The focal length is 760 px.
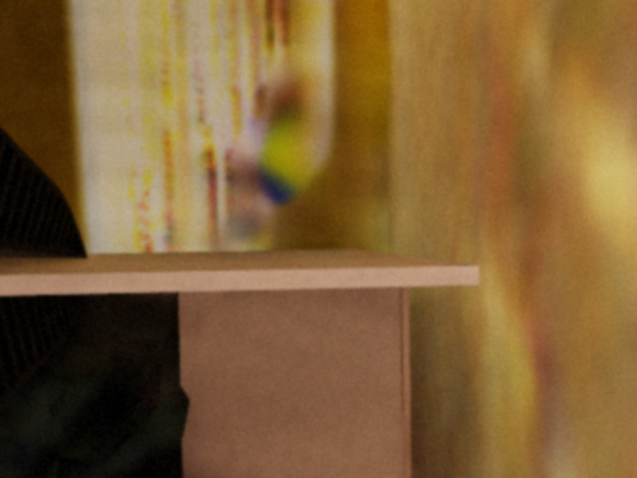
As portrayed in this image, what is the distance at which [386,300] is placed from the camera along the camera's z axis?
151 mm

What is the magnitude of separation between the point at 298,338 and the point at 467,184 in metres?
0.05

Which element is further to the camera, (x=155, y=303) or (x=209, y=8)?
(x=209, y=8)

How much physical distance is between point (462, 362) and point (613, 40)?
3.72 inches

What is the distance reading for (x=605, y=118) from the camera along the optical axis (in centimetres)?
10.1

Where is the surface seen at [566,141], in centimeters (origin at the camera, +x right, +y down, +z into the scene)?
(3.8, -1.5, 11.5)

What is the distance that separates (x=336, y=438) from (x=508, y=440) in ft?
0.12

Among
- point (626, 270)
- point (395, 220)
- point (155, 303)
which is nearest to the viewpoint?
point (626, 270)

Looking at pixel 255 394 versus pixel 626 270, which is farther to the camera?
pixel 255 394

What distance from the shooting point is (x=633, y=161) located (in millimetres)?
94

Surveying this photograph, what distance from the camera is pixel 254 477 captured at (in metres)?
0.17

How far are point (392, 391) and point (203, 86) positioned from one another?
163mm

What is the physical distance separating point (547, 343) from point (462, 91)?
0.240 feet

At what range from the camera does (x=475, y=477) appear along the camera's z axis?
16.5cm

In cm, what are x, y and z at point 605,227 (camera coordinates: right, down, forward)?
(3.9, -0.2, 10.1)

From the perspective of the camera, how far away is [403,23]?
247 mm

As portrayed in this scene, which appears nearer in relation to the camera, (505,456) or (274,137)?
(505,456)

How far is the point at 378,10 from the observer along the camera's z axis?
0.923 feet

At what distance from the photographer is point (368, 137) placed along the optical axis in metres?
0.28

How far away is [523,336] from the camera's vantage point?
5.28 inches

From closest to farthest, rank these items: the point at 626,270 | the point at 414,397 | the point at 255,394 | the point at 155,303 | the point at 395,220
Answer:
1. the point at 626,270
2. the point at 255,394
3. the point at 155,303
4. the point at 414,397
5. the point at 395,220

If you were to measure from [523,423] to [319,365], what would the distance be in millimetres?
44

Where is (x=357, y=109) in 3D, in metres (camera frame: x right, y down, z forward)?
(0.014, -0.047, 0.280)
